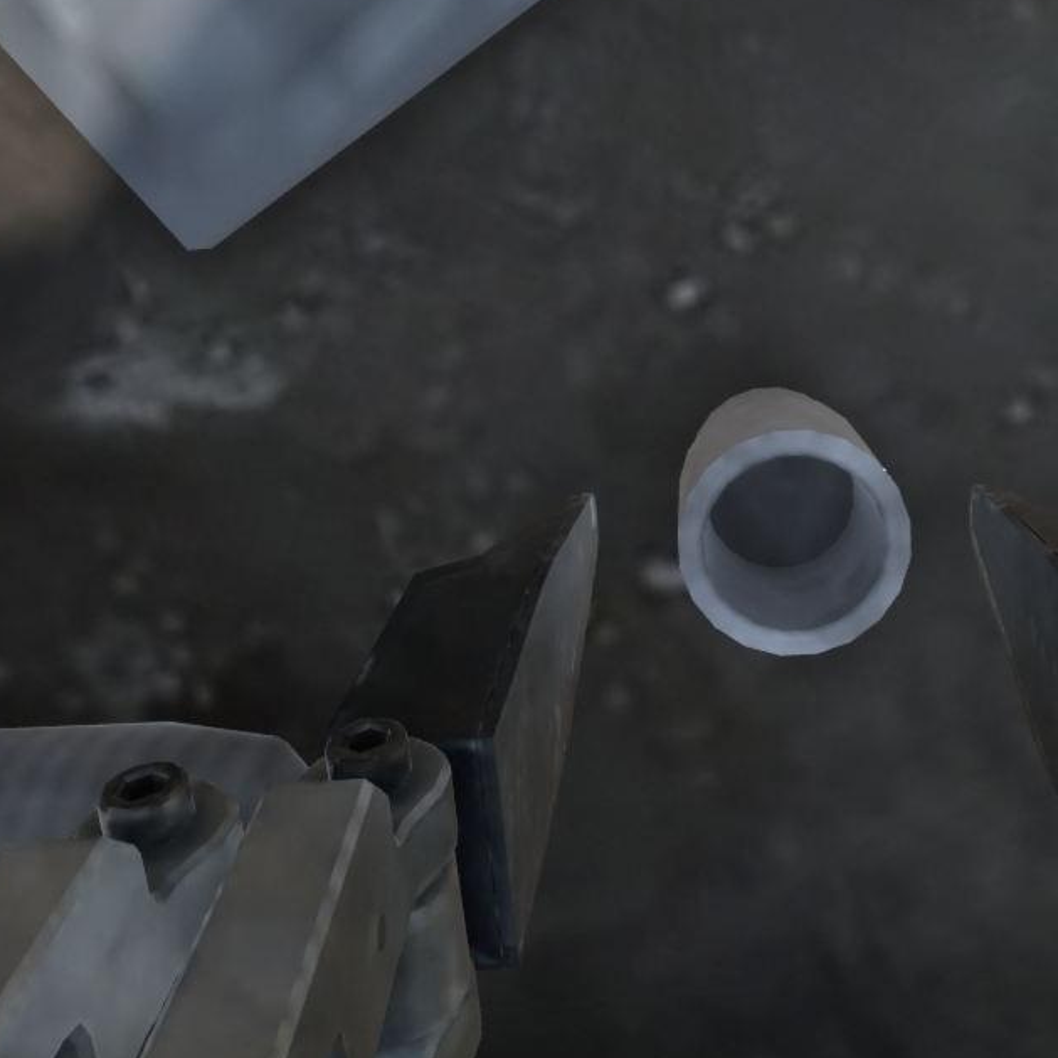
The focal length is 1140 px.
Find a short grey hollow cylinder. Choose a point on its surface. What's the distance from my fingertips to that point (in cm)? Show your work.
Where the fingertips would meet: at (781, 509), depth ≈ 13.9 cm
Short grey hollow cylinder: at (766, 559), depth ≈ 15.4 cm
Ahead = object depth - fingertip depth = 15.4 - 13.9 = 1.5 cm
Right of the fingertips ≈ -0.1 cm
Down from the fingertips ≈ 0.8 cm
Total distance = √(ahead² + right² + down²) = √(1.5² + (-0.1)² + 0.8²) = 1.7 cm
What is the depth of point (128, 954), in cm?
6.0
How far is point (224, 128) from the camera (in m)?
0.157
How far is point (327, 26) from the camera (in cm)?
15.5
